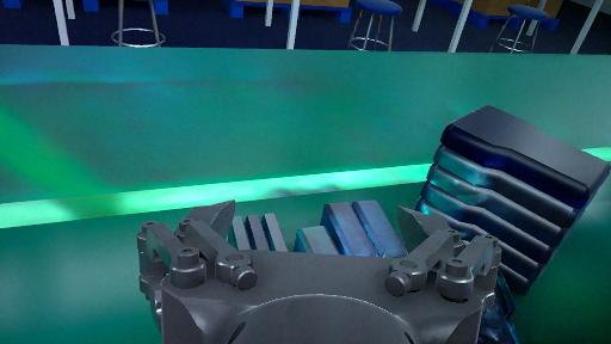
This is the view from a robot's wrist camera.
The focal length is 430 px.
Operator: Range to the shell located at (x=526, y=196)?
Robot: 16.4 inches or so.
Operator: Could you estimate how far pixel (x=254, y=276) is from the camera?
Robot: 4.8 inches from the camera.
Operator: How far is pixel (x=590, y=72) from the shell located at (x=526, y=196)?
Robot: Just about 38.7 inches.
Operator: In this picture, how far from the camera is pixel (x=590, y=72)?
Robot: That's 46.2 inches.
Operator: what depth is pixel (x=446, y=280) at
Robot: I'd estimate 4.8 inches.
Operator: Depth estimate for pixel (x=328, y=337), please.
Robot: 3.2 inches.
